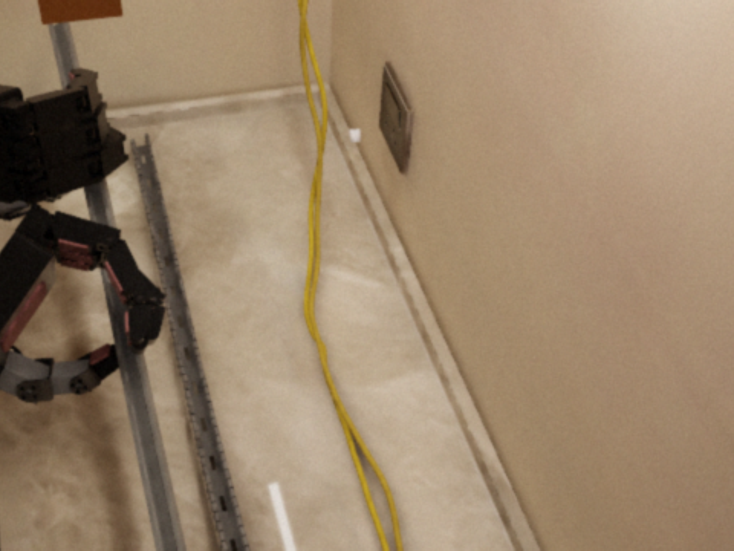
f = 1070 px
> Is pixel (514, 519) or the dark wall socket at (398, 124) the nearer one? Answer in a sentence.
It looks like pixel (514, 519) is nearer.
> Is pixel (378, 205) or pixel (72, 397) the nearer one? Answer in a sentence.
It looks like pixel (72, 397) is nearer.
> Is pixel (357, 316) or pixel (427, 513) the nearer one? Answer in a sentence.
It looks like pixel (427, 513) is nearer.
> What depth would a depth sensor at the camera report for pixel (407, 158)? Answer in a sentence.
The depth is 1207 mm.
